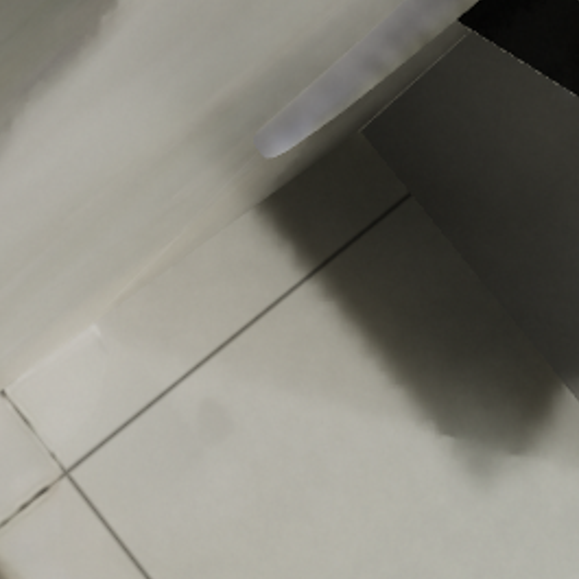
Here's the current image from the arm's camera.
Depth-wise, how much farther is the surface at column 556, row 564 than the surface at column 433, row 9?
approximately 4.2 ft
Could you tell me how far apart the surface at column 503, row 538 and the surface at column 195, row 414 really are?
approximately 1.3 ft
At what distance from the camera does the surface at column 503, row 538 appear?
approximately 4.7 ft
Give me the range from the camera to the surface at column 195, row 414.
approximately 4.2 ft
What's the z-distance of the surface at column 341, row 31 from the camera?
approximately 2.2 ft
Is the surface at column 9, row 230 less than 2 ft away from where the picture was taken?
yes
